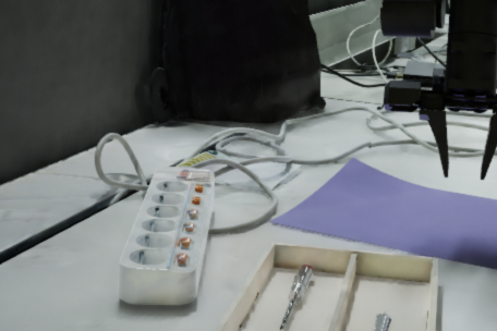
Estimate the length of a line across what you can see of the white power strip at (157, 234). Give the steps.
Physical span ≈ 7.7 cm
Edges: (131, 229), (205, 243)
Apparent span = √((205 − 131)² + (243 − 229)²) = 75 px
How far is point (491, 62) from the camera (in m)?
1.02
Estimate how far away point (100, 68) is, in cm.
143.4
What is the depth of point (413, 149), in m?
1.52
